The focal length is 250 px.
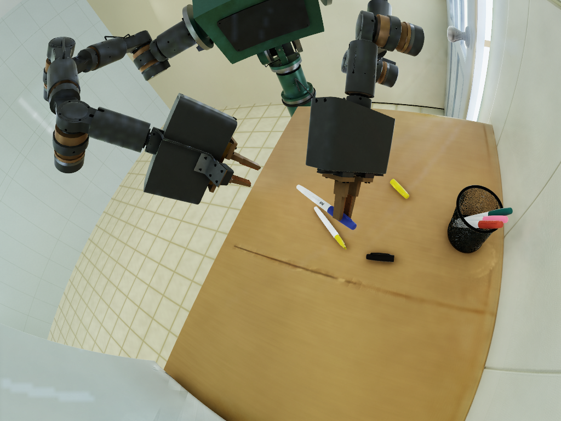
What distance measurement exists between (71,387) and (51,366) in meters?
0.044

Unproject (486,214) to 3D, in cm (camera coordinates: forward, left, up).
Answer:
(32.4, -35.0, -0.7)

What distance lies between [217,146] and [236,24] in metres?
0.468

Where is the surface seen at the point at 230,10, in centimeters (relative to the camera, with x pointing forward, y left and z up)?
(48.4, 12.8, 51.0)

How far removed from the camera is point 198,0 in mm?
481

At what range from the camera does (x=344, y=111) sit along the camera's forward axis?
271mm

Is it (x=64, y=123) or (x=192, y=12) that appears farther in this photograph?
(x=192, y=12)

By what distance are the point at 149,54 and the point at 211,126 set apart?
0.578m

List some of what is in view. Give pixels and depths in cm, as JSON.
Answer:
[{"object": "black mesh pen holder", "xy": [469, 241], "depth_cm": 34.0}, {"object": "yellow marker", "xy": [332, 231], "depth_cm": 49.2}, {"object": "blue marker", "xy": [310, 195], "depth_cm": 40.6}]

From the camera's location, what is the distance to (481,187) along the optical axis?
0.329 metres

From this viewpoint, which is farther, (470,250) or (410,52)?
(470,250)

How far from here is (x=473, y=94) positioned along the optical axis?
0.595m

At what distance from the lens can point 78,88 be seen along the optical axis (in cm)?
28.4

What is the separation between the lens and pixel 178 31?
21.86 inches

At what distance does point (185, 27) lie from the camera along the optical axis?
549mm

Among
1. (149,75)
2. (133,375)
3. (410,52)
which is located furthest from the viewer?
(149,75)

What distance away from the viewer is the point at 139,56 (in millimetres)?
591

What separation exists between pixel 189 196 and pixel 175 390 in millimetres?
367
